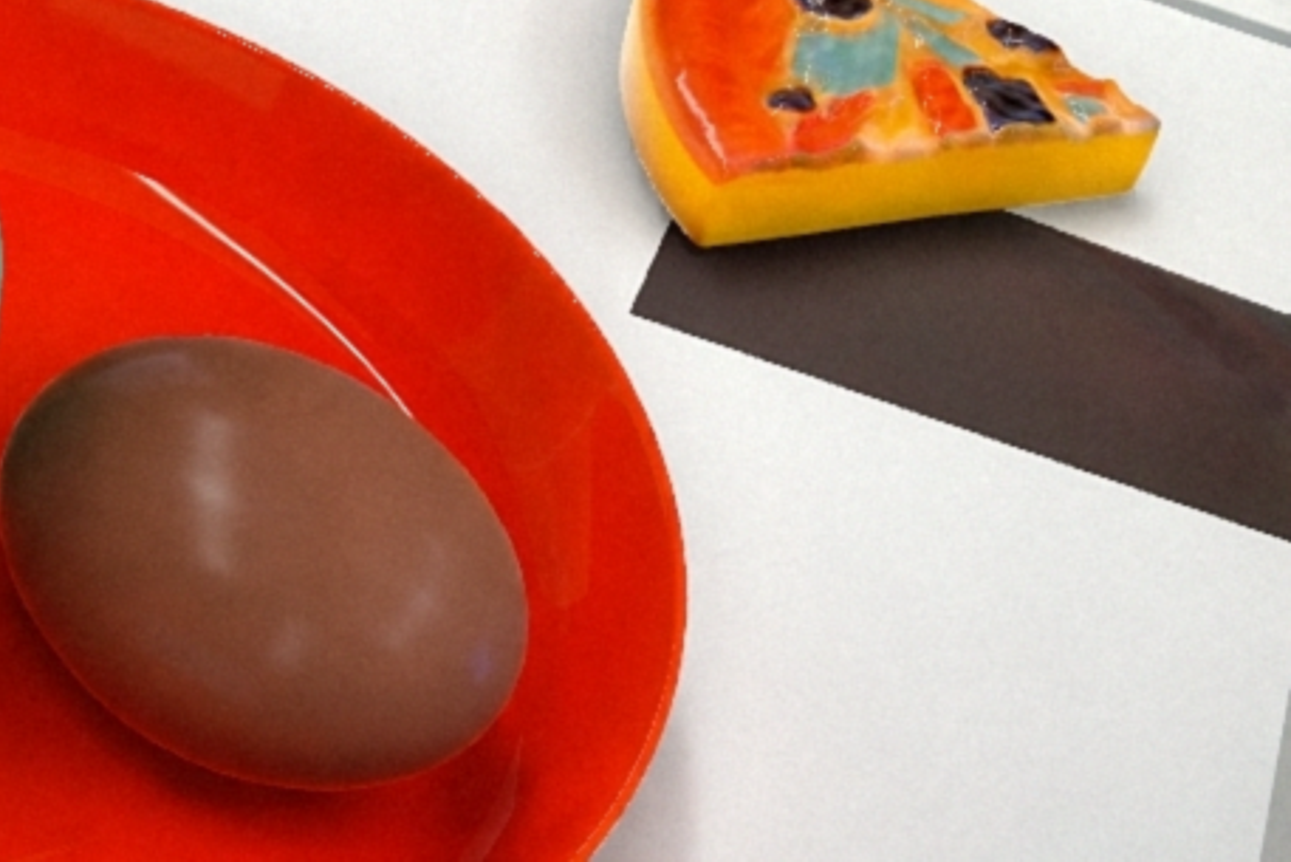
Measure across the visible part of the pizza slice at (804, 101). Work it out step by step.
Actual span ≈ 5.7 cm
Edge pixels: (630, 12), (1012, 208)
Apparent span = √((1012 − 630)² + (208 − 12)²) = 429 px
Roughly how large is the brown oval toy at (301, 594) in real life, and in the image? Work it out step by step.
Actual span ≈ 6.1 cm
Edge pixels: (36, 395), (484, 731)
Apparent span = √((484 − 36)² + (731 − 395)²) = 560 px
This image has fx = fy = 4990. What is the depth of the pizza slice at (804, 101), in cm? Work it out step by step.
Distance = focal length × actual span ÷ apparent span = 4990 × 5.7 ÷ 429 = 66.3 cm
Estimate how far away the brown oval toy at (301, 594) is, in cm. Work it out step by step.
Distance = focal length × actual span ÷ apparent span = 4990 × 6.1 ÷ 560 = 54.4 cm
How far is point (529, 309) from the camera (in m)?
0.59
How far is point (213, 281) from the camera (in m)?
0.61
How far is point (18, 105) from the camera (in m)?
0.62
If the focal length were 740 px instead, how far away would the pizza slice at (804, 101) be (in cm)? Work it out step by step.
Distance = focal length × actual span ÷ apparent span = 740 × 5.7 ÷ 429 = 9.8 cm
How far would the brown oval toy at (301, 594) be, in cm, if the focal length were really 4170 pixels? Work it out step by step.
Distance = focal length × actual span ÷ apparent span = 4170 × 6.1 ÷ 560 = 45.4 cm
